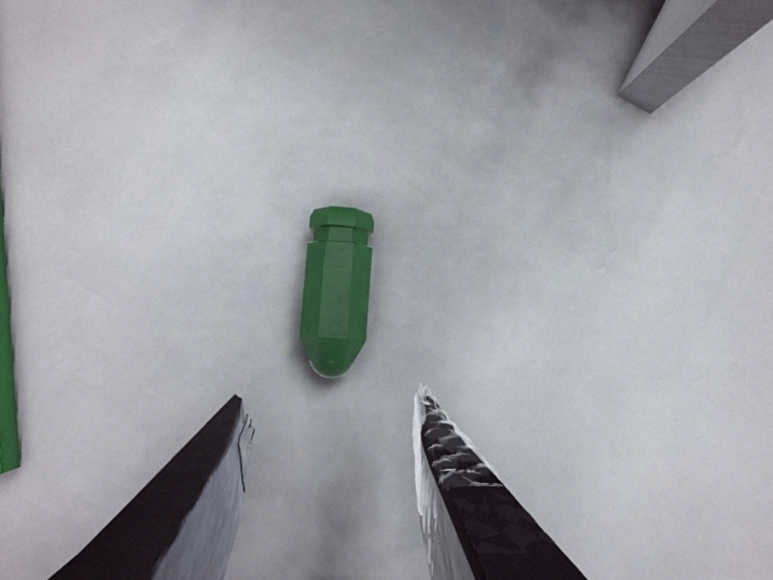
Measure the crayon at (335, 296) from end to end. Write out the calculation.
Actual span: about 4.3 cm
Edges: (330, 377), (341, 206)
Span in the image = sqrt((341 - 330)^2 + (377 - 206)^2) = 171 px
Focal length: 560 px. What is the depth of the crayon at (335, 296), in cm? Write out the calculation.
Distance from the camera = focal length * actual span / span in the image = 560 * 4.3 / 171 = 14.1 cm
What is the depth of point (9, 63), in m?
0.161
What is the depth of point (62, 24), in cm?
16.4
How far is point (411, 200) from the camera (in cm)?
16.4
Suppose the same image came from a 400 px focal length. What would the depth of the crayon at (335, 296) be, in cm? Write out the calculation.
Distance from the camera = focal length * actual span / span in the image = 400 * 4.3 / 171 = 10.1 cm
